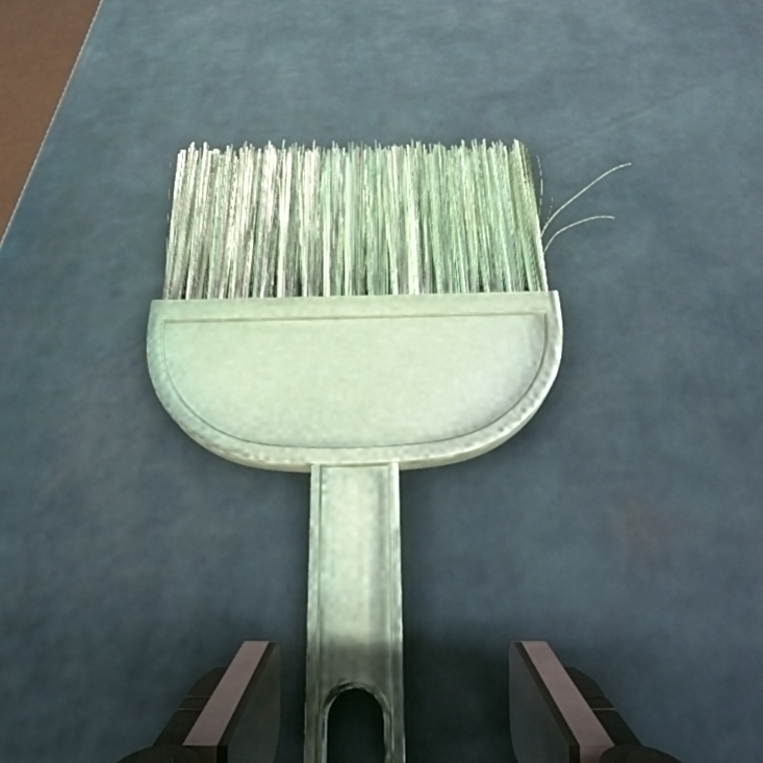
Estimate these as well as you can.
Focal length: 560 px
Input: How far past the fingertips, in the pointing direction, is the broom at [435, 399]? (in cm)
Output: about 3.4 centimeters
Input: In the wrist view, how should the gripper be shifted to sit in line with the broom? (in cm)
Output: right: 1.1 centimeters and up: 6.0 centimeters
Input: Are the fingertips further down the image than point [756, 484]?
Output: yes
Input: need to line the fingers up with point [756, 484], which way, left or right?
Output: right
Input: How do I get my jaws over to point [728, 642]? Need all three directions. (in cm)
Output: right: 7.7 centimeters, up: 0.4 centimeters and forward: 1.7 centimeters
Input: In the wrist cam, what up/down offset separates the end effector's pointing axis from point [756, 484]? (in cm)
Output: up: 3.7 centimeters
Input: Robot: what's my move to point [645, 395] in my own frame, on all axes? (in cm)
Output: right: 7.1 centimeters, up: 6.1 centimeters and forward: 4.3 centimeters
